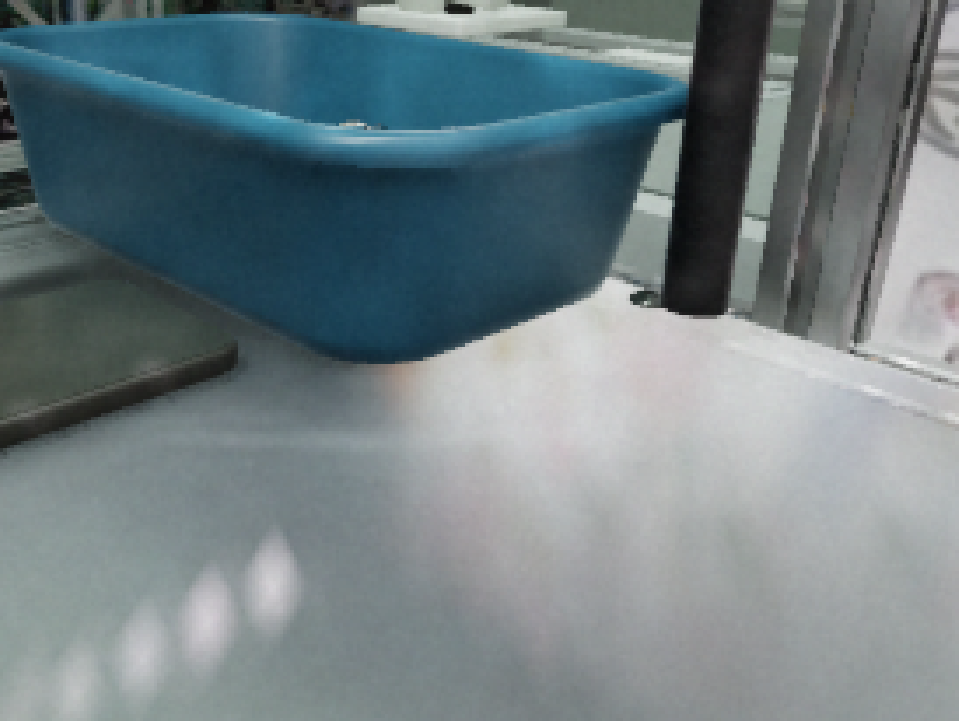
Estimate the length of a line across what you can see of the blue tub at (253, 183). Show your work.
Real size ~ 21.9 cm
Edge pixels: (21, 139), (622, 235)
Apparent size = sqrt((622 - 21)**2 + (235 - 139)**2) = 609 px
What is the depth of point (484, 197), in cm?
28.6
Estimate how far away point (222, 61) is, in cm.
48.6
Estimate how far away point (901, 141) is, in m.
0.322
